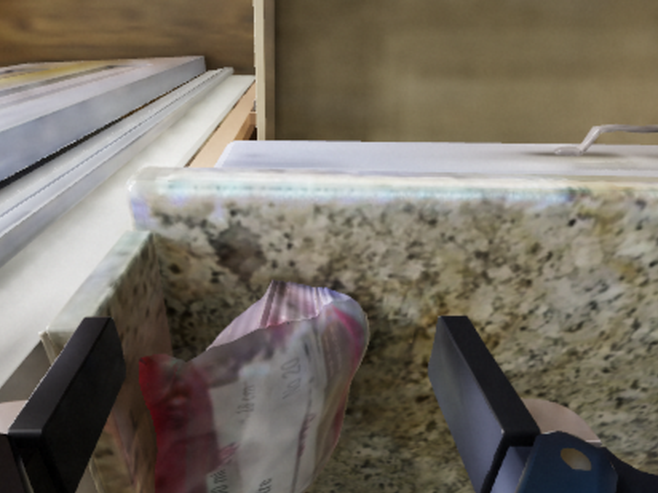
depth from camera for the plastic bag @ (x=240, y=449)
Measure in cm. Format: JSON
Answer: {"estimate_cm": 23.8}
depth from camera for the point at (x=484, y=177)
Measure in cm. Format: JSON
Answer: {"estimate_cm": 27.5}
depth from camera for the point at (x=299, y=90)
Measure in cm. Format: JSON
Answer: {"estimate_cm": 61.5}
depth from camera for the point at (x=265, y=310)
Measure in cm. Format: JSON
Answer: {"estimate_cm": 23.4}
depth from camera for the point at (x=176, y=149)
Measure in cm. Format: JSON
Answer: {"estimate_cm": 44.2}
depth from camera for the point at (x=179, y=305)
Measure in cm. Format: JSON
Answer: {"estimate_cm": 28.7}
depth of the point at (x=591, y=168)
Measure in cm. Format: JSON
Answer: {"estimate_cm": 37.1}
